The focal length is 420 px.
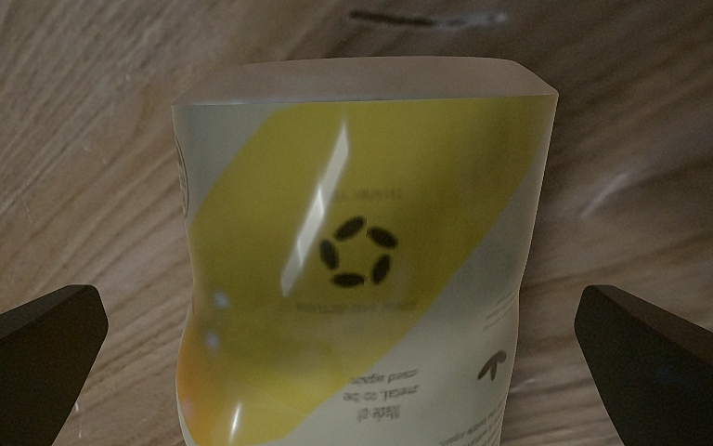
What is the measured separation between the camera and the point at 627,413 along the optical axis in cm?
6.3

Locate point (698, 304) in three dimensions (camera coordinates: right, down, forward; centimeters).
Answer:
(8.4, 2.0, 10.2)

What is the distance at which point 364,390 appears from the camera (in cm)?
6.5

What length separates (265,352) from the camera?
0.063m

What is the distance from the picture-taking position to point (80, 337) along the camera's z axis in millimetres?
69

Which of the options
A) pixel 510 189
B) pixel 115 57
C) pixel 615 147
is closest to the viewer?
pixel 510 189

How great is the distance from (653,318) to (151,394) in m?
0.186

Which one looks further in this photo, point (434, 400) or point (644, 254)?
point (644, 254)

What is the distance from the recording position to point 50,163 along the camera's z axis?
154 millimetres

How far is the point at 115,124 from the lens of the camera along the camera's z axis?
0.140m

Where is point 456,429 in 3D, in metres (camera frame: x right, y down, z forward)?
(0.018, 0.037, 0.074)

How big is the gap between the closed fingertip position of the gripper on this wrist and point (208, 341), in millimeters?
24

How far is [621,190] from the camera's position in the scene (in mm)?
100

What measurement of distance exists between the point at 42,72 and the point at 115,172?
4.1cm

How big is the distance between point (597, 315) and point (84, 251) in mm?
175

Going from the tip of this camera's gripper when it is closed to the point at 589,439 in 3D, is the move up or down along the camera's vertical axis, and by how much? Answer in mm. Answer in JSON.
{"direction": "down", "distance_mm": 48}

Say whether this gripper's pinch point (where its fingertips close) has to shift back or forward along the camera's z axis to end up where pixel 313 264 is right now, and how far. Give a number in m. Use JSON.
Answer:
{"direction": "back", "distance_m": 0.023}

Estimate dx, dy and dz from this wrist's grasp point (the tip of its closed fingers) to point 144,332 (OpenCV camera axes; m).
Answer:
(-0.083, 0.028, 0.091)

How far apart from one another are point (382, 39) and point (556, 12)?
1.59 inches

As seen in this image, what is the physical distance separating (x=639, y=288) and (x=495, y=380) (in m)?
0.055

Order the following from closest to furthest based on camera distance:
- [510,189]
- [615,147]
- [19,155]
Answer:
[510,189], [615,147], [19,155]

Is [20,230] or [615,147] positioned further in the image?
[20,230]

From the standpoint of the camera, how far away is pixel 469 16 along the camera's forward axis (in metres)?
0.098

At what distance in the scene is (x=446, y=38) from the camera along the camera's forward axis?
101 millimetres

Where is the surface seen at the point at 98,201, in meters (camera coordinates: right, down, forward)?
(-0.095, -0.008, 0.153)

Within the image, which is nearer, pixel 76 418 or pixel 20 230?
pixel 20 230

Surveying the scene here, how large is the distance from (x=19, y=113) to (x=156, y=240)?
0.225 ft
